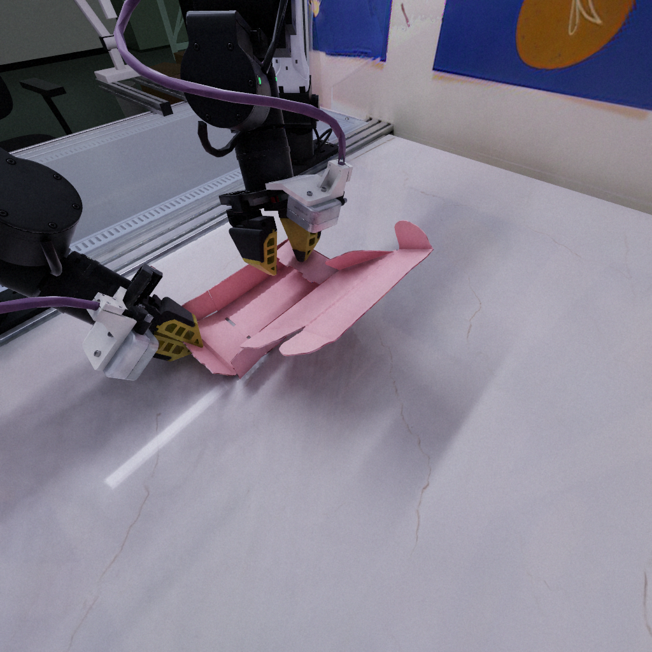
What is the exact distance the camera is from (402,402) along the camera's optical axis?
34.2cm

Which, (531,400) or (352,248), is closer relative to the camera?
(531,400)

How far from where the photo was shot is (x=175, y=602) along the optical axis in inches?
9.45

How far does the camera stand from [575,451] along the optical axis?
0.31m

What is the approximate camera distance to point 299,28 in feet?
1.59

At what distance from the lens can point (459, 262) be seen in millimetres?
488

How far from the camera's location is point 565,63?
56.1 cm

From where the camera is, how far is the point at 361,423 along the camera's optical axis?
1.073 ft

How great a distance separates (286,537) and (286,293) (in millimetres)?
288

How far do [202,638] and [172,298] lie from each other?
1.206 ft

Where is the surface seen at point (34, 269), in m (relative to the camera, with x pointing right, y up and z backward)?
(-0.248, 0.049, -0.265)

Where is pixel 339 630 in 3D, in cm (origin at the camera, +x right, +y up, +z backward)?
(1.0, -22.5, -23.0)

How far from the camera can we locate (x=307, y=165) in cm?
67.4

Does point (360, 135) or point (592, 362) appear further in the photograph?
point (360, 135)

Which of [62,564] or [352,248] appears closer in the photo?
[62,564]

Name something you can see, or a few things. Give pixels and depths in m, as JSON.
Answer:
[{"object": "pink box", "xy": [232, 353], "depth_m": 0.375}]

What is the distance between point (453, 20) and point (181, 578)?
38.37 inches

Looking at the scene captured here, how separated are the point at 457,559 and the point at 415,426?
0.11 metres
